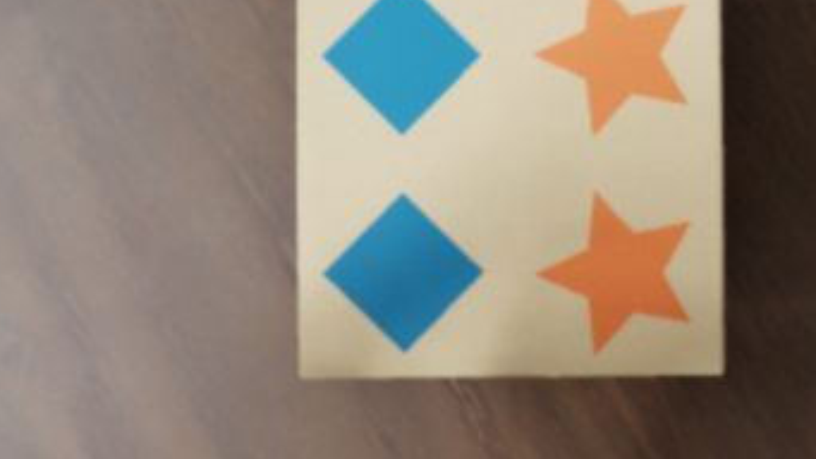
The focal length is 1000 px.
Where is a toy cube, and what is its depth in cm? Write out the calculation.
Pixel: (582, 194)
Edges: (296, 163), (722, 163)
Span in pixels = 722 - 296 = 426 px
Real span ≈ 4.9 cm
Depth = focal length × real span / span in pixels = 1000 × 4.9 / 426 = 11.5 cm
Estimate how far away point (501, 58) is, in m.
0.115
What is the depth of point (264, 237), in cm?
16.4
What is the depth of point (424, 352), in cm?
11.4
